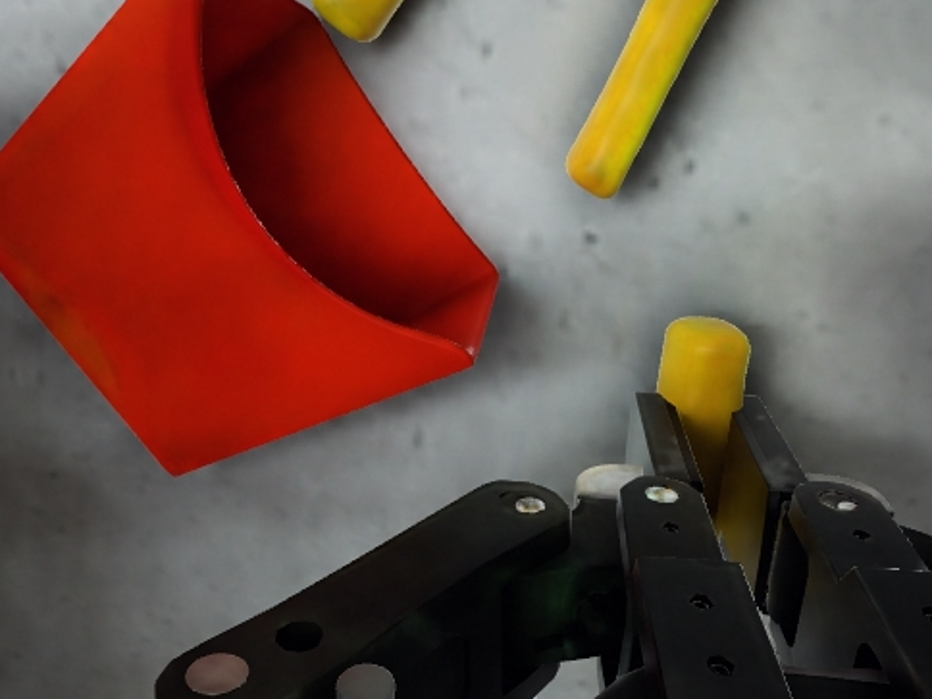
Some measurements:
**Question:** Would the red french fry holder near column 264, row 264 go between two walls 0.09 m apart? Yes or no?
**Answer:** Yes.

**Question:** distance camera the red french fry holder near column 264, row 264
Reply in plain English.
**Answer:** I'd say 0.133 m.

